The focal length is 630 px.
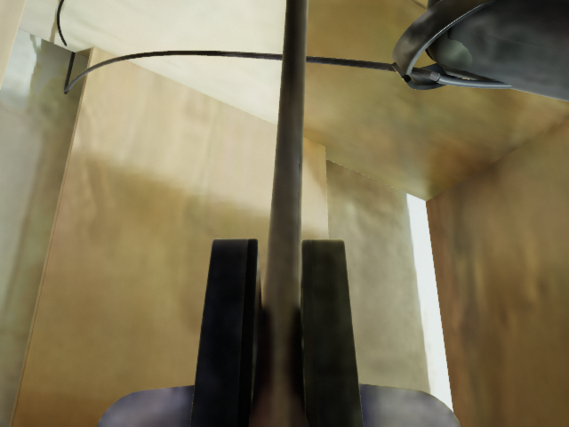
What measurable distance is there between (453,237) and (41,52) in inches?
21.44

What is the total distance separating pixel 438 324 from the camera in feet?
2.819

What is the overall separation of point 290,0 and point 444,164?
2.127 feet

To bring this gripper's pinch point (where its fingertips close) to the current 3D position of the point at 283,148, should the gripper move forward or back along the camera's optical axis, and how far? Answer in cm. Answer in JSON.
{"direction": "forward", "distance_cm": 5.3}

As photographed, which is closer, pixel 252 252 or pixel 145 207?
pixel 252 252

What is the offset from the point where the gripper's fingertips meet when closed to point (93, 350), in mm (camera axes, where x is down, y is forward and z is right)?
(98, 398, -151)

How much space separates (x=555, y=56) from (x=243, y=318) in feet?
0.768

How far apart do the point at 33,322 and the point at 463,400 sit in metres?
0.496

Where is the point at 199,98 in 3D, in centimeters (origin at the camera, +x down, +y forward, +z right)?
(-12.6, 68.7, -9.3)

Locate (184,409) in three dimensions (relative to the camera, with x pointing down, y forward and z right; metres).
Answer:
(0.024, 0.078, -0.012)

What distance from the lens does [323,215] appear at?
2.376 feet

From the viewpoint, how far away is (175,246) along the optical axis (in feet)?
1.932

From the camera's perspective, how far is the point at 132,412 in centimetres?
7.8

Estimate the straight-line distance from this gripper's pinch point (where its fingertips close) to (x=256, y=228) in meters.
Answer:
0.553

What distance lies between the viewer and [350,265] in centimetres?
80.6

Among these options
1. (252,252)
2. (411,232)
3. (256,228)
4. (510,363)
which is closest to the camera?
(252,252)

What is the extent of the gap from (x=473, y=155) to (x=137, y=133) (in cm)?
42.2

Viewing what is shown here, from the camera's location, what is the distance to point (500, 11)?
0.907 feet

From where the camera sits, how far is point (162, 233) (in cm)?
58.6

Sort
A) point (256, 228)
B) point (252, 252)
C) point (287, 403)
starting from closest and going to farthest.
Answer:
point (287, 403)
point (252, 252)
point (256, 228)

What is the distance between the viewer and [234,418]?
74 mm

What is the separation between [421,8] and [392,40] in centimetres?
4.6

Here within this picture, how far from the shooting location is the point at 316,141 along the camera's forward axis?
77.0 centimetres

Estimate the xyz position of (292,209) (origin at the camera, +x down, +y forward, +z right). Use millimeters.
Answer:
(-1, 139, 2)

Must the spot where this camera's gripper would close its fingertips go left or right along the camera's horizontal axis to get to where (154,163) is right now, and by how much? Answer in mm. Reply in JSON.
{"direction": "left", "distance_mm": 126}

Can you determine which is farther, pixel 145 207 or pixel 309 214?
pixel 309 214

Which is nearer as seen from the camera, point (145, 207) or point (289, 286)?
point (289, 286)
